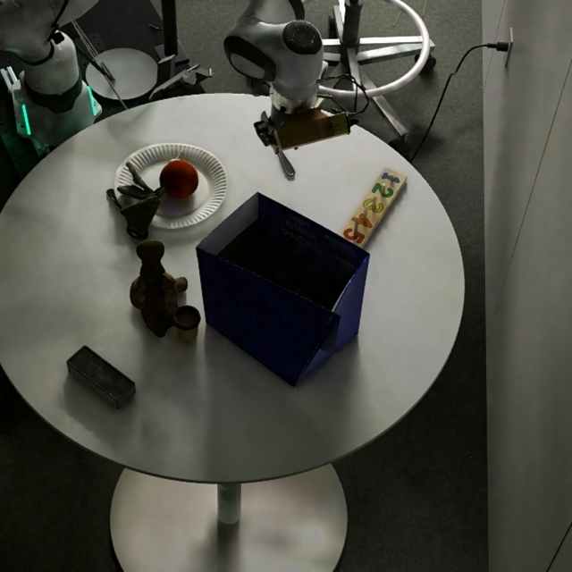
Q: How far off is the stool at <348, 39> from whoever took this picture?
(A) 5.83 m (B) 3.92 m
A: (B)
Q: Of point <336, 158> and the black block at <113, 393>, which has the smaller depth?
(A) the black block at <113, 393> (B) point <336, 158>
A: (A)
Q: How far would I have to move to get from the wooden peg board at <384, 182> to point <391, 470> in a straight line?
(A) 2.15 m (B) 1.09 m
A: (B)
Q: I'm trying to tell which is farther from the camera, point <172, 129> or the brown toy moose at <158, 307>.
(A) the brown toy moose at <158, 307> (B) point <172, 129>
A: (B)
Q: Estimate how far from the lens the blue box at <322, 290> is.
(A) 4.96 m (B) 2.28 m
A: (B)
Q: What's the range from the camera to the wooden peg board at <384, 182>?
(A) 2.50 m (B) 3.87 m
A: (A)
